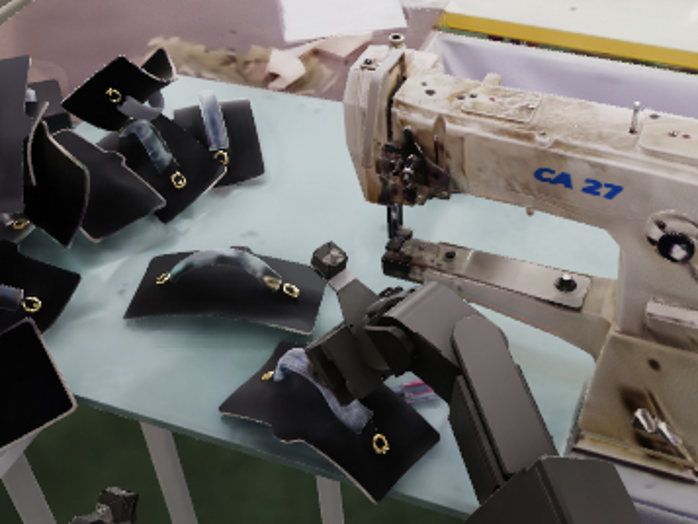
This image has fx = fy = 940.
The black curved panel at (106, 94) and the white paper sheet at (319, 18): distance?
0.60 m

Is the white sewing machine at (671, 280) nearer to the point the photo was taken from than the white paper sheet at (319, 18)?
Yes

Distance between the surface at (517, 120) and the white sewing machine at (671, 280) please
0.22 m

What's the distance to the surface at (6, 153) from the camera position?
1.30 m

Give the depth of the surface at (8, 384) relative to the camera.
1.13 m

